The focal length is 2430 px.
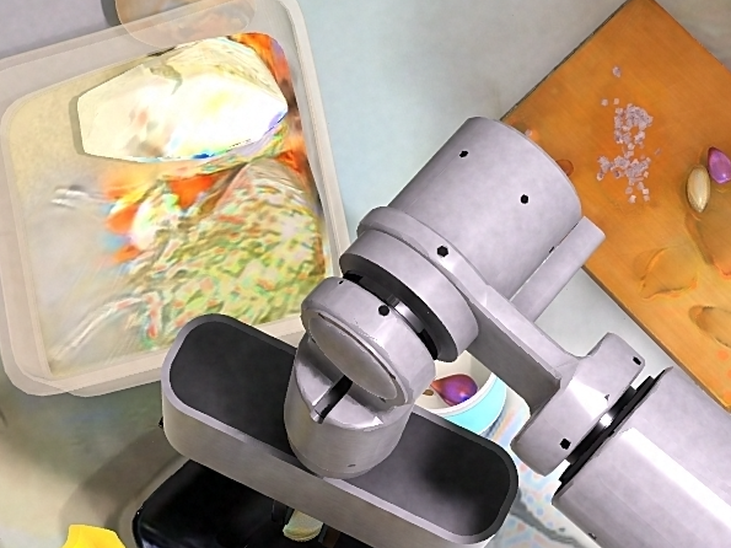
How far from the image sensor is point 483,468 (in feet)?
3.476

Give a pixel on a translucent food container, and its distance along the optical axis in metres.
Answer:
(70, 60), 1.355 metres

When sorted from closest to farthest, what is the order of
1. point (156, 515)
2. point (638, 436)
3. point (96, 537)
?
1. point (638, 436)
2. point (96, 537)
3. point (156, 515)

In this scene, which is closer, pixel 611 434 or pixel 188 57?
pixel 611 434

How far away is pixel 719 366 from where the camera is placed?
130.7 cm

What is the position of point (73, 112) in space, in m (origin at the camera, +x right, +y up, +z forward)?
(-0.165, 0.091, 1.372)

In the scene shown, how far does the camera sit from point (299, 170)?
1.335m

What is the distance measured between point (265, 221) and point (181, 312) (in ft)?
0.220

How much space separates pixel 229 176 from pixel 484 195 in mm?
428

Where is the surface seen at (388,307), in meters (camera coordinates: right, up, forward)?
(0.009, -0.013, 0.906)

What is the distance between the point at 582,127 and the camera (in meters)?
1.358

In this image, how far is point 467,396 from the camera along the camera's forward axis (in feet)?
4.333

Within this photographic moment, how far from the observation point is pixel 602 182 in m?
1.347

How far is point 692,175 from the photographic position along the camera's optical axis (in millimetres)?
1333

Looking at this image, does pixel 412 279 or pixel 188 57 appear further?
pixel 188 57

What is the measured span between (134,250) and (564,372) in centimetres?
47.1

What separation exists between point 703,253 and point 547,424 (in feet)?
1.443

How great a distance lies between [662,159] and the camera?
1346 millimetres
